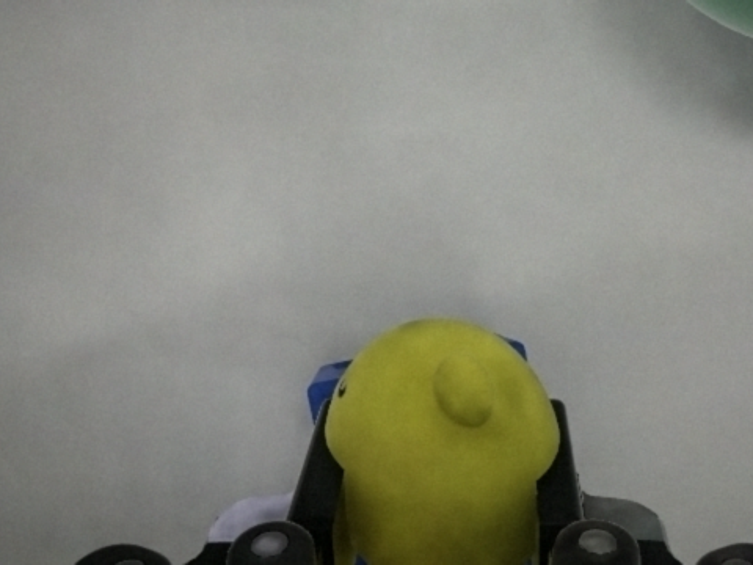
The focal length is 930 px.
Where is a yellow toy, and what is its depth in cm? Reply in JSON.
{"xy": [457, 405], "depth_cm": 13.5}
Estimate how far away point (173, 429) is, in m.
0.267
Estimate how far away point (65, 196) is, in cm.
26.4
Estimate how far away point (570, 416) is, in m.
0.281
